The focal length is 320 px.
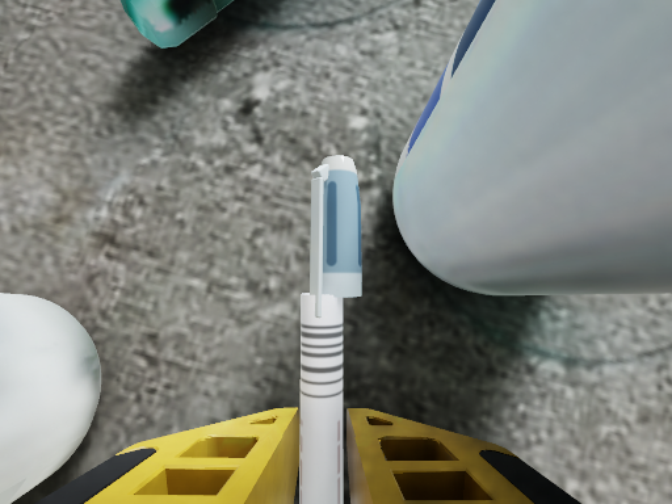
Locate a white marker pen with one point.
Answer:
[320,473]

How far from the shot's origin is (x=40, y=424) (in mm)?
84

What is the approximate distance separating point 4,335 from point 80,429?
0.131 ft

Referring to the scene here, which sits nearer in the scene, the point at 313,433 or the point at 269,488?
the point at 269,488

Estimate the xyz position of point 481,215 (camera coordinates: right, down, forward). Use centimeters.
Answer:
(2.9, -0.7, 6.4)

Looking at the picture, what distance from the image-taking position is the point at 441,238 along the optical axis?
0.087 m

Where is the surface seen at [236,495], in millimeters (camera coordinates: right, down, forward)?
(-12, 31, 40)

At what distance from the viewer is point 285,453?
0.063 m

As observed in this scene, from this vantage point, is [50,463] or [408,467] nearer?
[408,467]

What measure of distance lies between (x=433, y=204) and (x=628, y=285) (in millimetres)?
41

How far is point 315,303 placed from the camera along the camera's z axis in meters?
0.077

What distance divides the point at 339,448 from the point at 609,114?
0.080 meters

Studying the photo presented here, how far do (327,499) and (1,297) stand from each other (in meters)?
0.111

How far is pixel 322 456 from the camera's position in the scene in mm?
74

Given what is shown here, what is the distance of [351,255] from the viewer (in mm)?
79

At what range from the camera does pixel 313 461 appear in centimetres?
7.4

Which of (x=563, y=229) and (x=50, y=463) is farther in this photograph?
(x=50, y=463)

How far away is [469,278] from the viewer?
96mm
